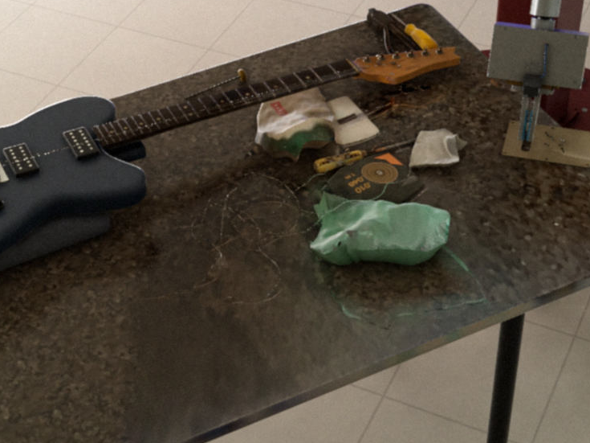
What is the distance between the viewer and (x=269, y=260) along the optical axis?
1.710 metres

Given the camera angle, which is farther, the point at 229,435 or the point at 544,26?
the point at 229,435

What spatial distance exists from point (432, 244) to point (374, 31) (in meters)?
0.606

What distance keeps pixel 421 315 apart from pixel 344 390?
903 millimetres

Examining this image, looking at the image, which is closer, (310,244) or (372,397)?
(310,244)

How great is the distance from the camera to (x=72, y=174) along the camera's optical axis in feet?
5.671

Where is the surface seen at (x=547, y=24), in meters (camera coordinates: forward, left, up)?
(1.784, -0.387, 0.301)

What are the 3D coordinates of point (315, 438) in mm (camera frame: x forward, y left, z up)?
(2404, -41, -446)

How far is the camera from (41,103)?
128.81 inches

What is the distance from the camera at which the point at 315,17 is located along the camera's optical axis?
3527mm

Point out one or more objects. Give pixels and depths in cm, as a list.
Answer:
- beige cover plate [572,155]: 184.9 cm
- green plastic bag [355,230]: 165.4 cm
- yellow screwdriver [323,166]: 183.5 cm

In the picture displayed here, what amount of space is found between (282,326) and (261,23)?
80.27 inches

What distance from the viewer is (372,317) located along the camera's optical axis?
1.623m

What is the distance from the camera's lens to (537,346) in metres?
2.557

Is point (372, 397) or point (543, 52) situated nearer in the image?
point (543, 52)

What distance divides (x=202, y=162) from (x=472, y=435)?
2.957 feet

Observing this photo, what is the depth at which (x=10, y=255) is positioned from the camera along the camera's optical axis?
1.695m

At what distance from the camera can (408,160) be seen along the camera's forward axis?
1.861 metres
